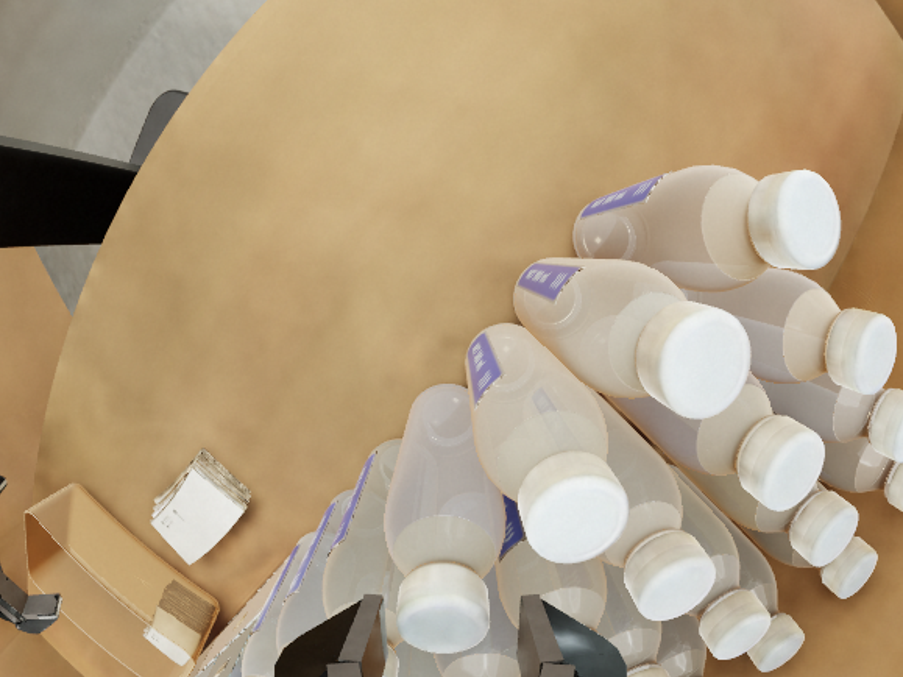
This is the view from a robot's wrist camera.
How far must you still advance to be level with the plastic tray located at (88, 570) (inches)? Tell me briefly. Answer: About 5.9 inches along the axis.
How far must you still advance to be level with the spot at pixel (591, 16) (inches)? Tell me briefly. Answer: About 4.5 inches along the axis.
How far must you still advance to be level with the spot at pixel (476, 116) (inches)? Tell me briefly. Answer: About 5.5 inches along the axis.
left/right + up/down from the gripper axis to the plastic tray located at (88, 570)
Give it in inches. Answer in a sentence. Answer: The move is 14.3 inches to the left and 5.0 inches down.
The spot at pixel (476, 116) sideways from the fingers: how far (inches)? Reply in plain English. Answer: Roughly 0.6 inches to the right for the spot at pixel (476, 116).
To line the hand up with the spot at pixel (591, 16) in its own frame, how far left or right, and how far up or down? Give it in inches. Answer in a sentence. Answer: In gripper coordinates, pointing the fingers straight at the spot at pixel (591, 16) calls for a shift of 4.4 inches to the right and 14.3 inches up.
